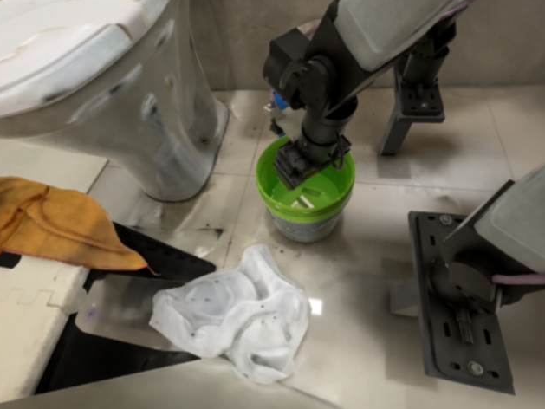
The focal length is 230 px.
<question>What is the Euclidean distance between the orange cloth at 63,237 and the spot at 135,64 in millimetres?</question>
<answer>264 mm.</answer>
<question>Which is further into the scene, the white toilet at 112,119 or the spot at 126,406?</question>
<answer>The white toilet at 112,119.</answer>
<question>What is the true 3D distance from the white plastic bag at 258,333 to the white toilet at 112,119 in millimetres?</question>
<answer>407 mm.</answer>
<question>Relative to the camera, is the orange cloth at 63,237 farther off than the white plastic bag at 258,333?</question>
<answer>No.</answer>
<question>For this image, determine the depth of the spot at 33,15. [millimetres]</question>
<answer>362 mm.</answer>
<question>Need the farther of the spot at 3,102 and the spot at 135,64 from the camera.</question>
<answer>The spot at 135,64.</answer>
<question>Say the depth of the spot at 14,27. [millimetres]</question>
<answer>345 mm.</answer>
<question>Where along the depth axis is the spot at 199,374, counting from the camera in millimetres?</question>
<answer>322 mm.</answer>
